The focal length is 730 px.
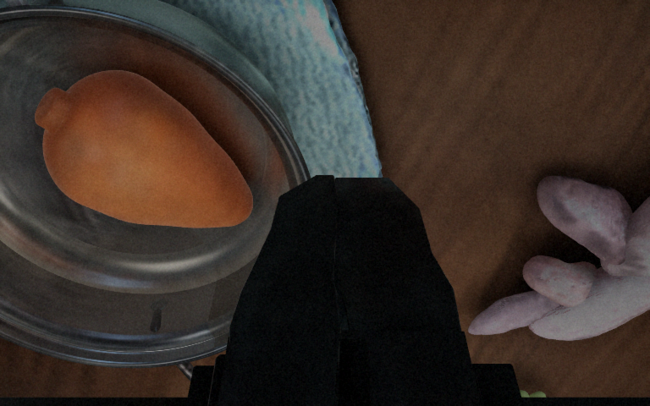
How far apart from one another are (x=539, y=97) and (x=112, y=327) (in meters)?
0.131

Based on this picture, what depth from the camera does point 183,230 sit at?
208mm

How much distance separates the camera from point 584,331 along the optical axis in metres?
0.220

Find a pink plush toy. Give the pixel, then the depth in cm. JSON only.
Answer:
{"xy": [583, 289], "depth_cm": 21.2}

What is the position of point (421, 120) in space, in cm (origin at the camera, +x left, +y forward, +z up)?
(-2.6, 19.7, 2.2)

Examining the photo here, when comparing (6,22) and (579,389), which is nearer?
(6,22)

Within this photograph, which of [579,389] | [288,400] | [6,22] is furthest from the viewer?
[579,389]

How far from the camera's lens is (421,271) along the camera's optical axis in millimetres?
98

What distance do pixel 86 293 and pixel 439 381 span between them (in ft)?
0.500

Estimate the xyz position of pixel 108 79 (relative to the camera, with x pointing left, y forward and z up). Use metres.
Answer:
(0.047, 0.159, 0.027)

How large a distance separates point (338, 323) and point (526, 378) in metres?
0.189

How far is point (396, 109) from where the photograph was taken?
195 mm

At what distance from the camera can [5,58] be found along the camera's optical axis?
0.582 ft

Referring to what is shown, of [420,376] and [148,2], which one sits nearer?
[420,376]

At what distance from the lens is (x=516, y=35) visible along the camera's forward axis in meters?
0.183

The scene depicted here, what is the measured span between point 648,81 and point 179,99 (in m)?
0.121

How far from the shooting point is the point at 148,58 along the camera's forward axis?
17.7 centimetres

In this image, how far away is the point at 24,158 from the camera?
0.195 m
